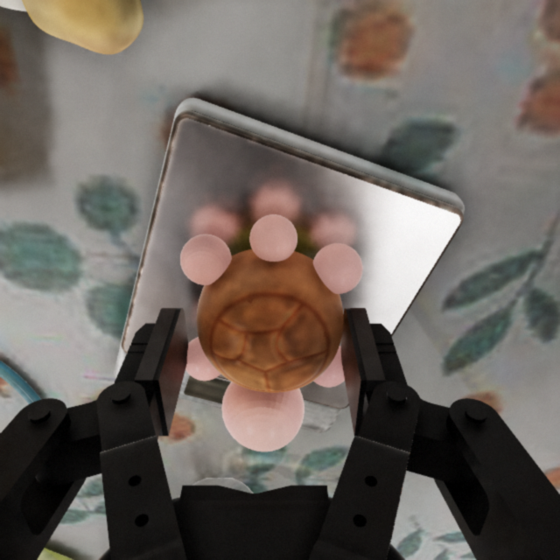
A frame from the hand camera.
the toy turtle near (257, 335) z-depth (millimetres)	144
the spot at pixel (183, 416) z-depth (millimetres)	233
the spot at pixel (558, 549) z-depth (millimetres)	89
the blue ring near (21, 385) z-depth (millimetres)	216
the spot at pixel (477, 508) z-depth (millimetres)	117
